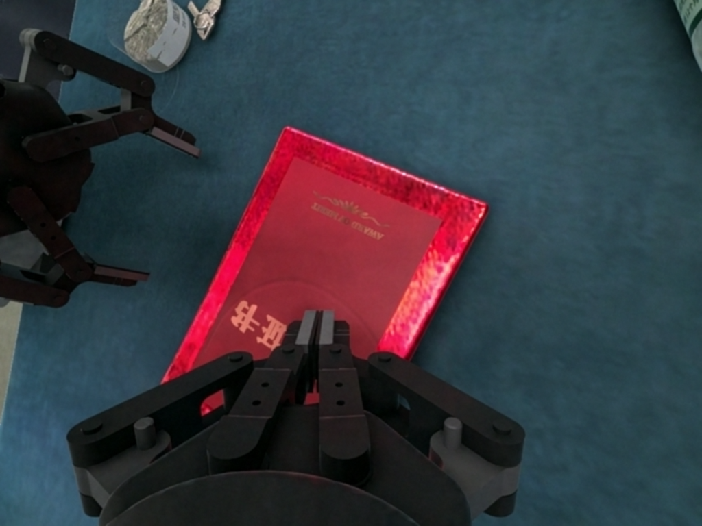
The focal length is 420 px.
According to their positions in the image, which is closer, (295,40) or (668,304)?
(668,304)

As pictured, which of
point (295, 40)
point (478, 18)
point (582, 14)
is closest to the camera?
point (582, 14)

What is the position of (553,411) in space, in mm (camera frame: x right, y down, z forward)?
(105, 77, 216)

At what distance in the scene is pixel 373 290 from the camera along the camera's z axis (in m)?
0.25

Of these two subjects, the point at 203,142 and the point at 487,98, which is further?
the point at 203,142

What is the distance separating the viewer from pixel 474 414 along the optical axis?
0.393 feet

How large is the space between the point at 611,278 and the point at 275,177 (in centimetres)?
21.1

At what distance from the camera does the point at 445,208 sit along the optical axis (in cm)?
23.9

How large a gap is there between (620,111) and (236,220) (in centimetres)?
25.1

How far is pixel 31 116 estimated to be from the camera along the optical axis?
0.683ft

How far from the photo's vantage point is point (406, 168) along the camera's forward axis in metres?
0.26

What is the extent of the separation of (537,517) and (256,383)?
17.8 centimetres

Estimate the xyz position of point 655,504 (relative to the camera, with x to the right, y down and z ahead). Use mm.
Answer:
(142, 113, 195)

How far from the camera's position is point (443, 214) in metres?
0.24

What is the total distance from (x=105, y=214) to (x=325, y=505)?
15.16 inches

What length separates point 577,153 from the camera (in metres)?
0.23

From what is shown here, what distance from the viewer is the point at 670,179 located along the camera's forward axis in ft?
0.68
